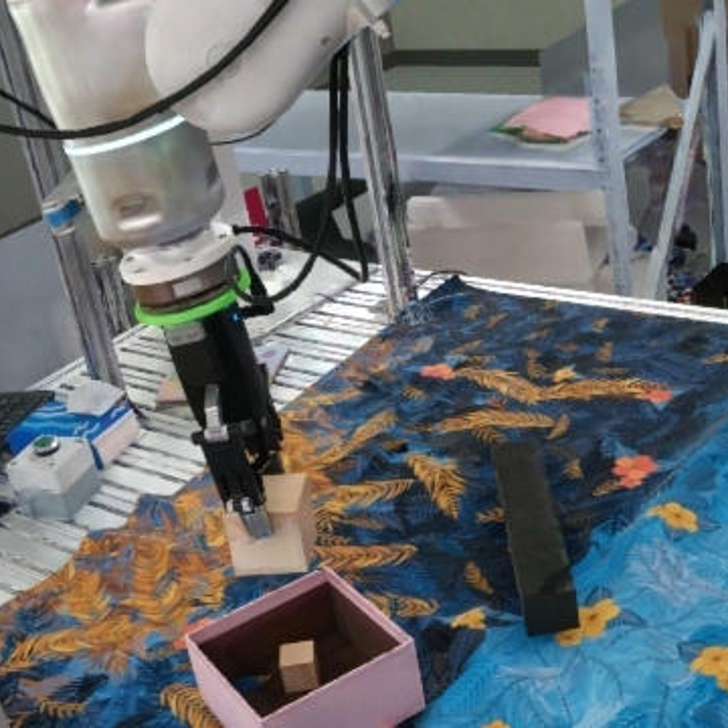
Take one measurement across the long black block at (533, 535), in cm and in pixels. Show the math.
Actual span ≈ 4.9 cm
Edge pixels: (508, 541), (559, 531)
Span in the image = √((559 − 508)² + (541 − 531)²) = 52 px
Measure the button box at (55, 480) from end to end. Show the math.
Actual span ≈ 10.0 cm
Edge pixels: (41, 437), (68, 519)
Span in the image = √((68 − 41)² + (519 − 437)²) = 86 px
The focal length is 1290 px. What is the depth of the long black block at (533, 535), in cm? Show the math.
Distance from the camera = focal length × actual span ÷ span in the image = 1290 × 4.9 ÷ 52 = 121.6 cm
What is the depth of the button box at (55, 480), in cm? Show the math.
Distance from the camera = focal length × actual span ÷ span in the image = 1290 × 10.0 ÷ 86 = 150.0 cm
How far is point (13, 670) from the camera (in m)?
1.237
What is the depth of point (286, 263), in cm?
205.5
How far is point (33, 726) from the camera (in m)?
1.156
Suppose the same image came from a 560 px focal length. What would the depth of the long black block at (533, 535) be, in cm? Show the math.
Distance from the camera = focal length × actual span ÷ span in the image = 560 × 4.9 ÷ 52 = 52.8 cm
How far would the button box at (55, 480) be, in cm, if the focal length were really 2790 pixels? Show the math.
Distance from the camera = focal length × actual span ÷ span in the image = 2790 × 10.0 ÷ 86 = 324.4 cm
